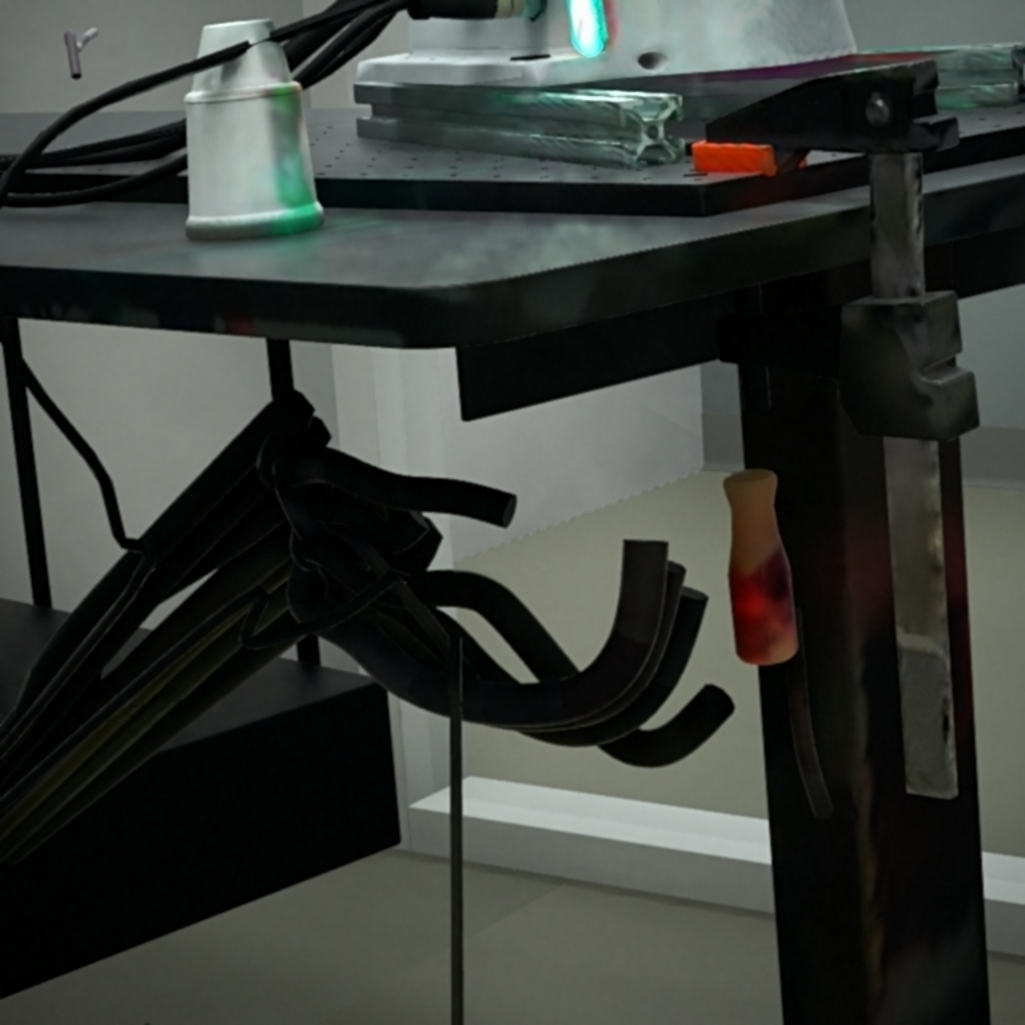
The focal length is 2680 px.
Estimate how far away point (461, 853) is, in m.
0.942
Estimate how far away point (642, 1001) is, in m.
2.319
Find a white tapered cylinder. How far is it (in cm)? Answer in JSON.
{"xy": [231, 159], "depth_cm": 96.5}
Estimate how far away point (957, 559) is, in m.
1.108
